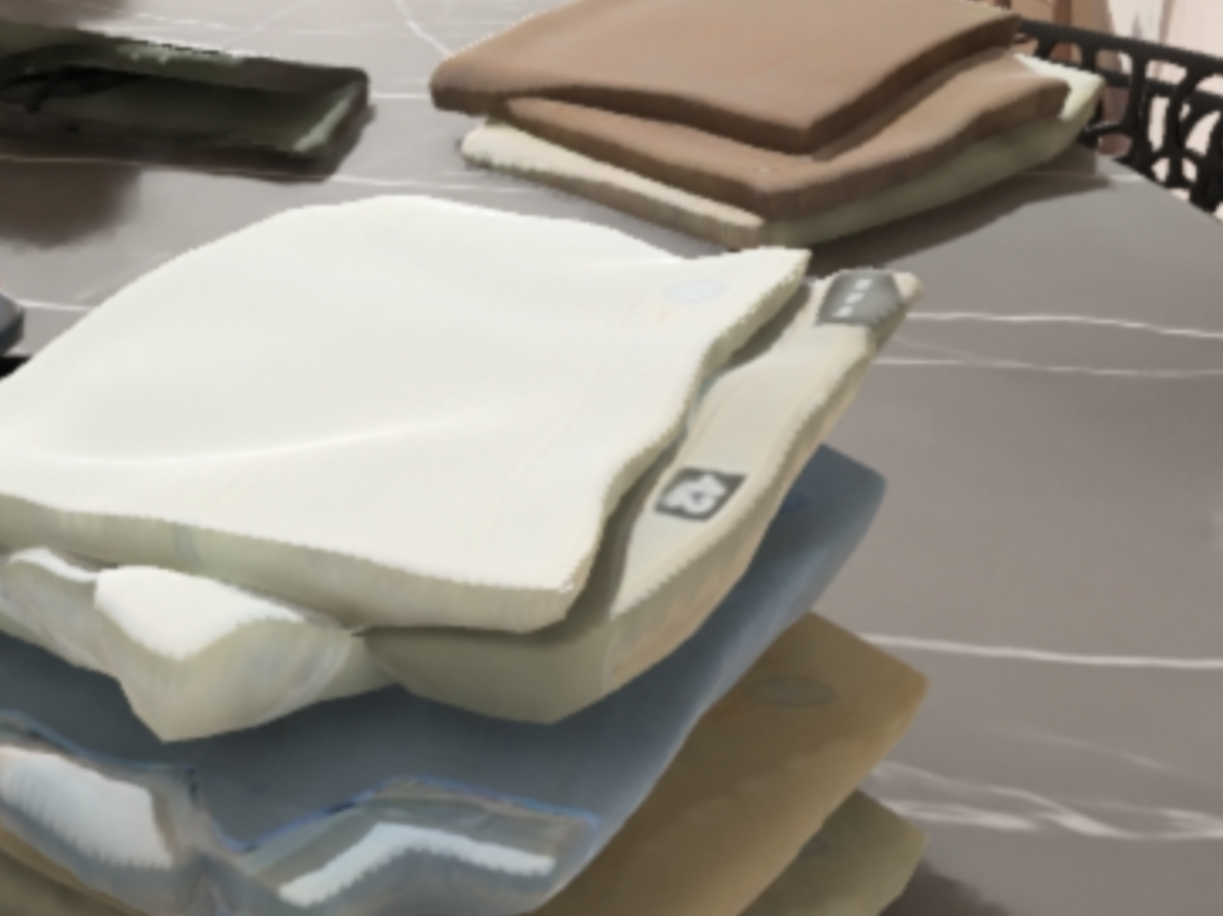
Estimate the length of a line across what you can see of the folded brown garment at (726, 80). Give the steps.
True size ≈ 27.6 cm
Endpoints: (492, 34), (993, 134)
Size in pixels = sqrt((993 - 492)^2 + (134 - 34)^2) = 511 px
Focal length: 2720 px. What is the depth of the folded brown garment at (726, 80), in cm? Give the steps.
Depth = focal length * true size / size in pixels = 2720 * 27.6 / 511 = 146.9 cm
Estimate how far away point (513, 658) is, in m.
0.72
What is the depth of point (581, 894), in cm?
77.1
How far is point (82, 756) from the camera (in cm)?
81.5
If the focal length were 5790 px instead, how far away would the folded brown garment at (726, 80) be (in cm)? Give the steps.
Depth = focal length * true size / size in pixels = 5790 * 27.6 / 511 = 312.7 cm
